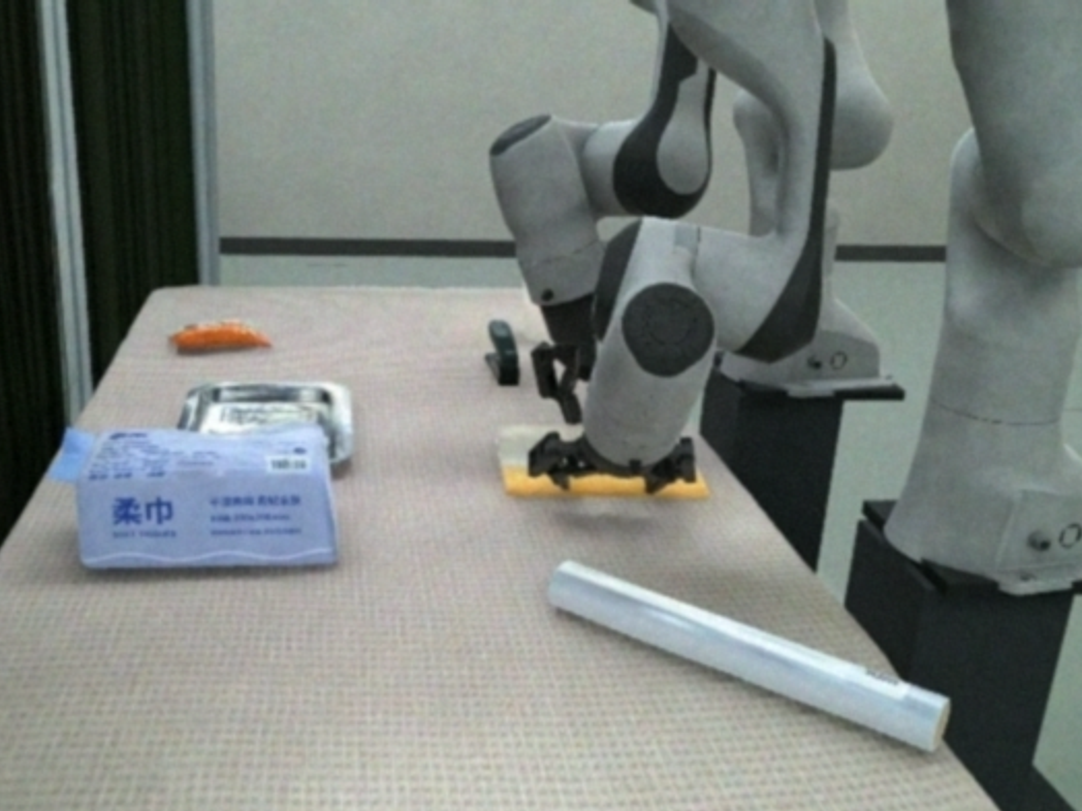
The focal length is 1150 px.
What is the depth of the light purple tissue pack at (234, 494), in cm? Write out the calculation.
True size ≈ 20.9 cm
Opposite edges: (76, 499), (332, 492)
Size in pixels = √((332 - 76)² + (499 - 492)²) = 256 px
Depth = focal length · true size / size in pixels = 1150 · 20.9 / 256 = 93.9 cm
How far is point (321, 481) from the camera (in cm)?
97.5
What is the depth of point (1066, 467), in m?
0.995
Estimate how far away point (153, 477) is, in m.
0.949
